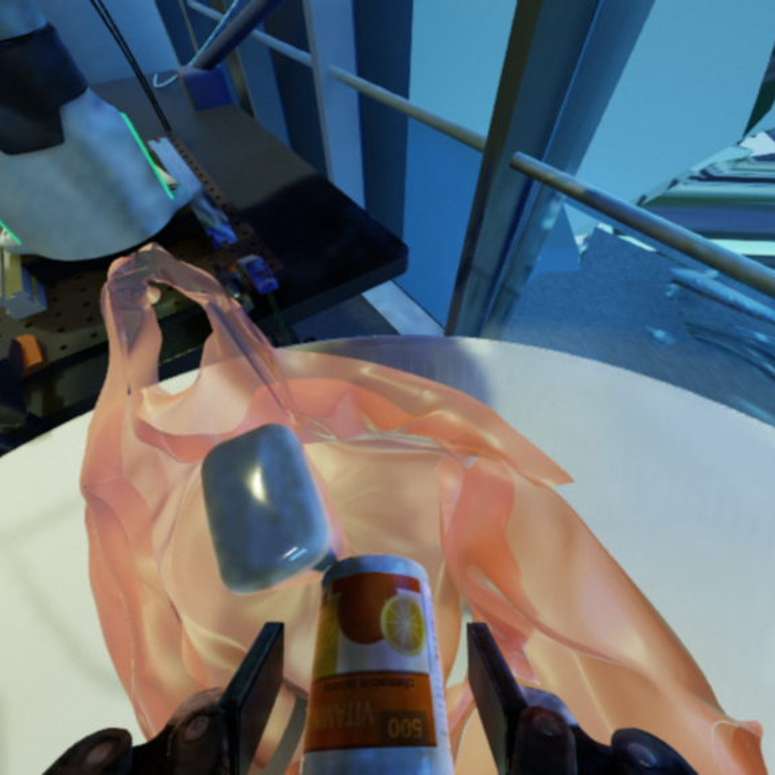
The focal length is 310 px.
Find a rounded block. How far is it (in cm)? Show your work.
Position in the image: (275, 521)
Opposite edges: (242, 433), (293, 586)
Span in the image = √((293 − 242)² + (586 − 433)²) = 161 px
True span ≈ 6.4 cm
Depth = focal length × true span ÷ span in the image = 310 × 6.4 ÷ 161 = 12.3 cm
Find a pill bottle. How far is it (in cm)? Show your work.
Position in the image: (370, 668)
Opposite edges: (312, 663), (439, 663)
Span in the image = 439 − 312 = 127 px
True span ≈ 5.2 cm
Depth = focal length × true span ÷ span in the image = 310 × 5.2 ÷ 127 = 12.7 cm
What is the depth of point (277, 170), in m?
0.49
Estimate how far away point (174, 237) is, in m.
0.37
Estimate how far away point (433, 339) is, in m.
0.28
